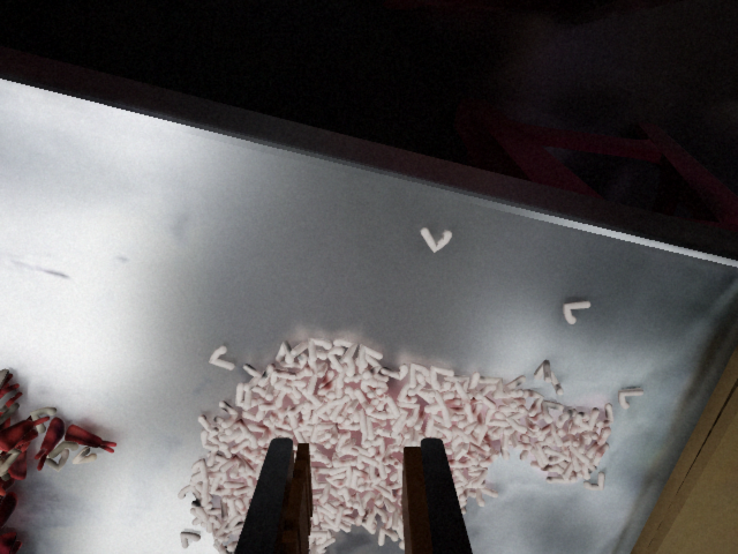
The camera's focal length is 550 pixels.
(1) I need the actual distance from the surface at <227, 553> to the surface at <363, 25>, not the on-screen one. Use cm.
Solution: Roughly 80.4cm in a straight line.
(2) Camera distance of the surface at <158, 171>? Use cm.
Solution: Maybe 13.9cm.
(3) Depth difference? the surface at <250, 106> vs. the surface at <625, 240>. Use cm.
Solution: Roughly 74.3cm farther from the camera.
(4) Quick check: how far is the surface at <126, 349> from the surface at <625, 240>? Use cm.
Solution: It comes to 14.5cm.
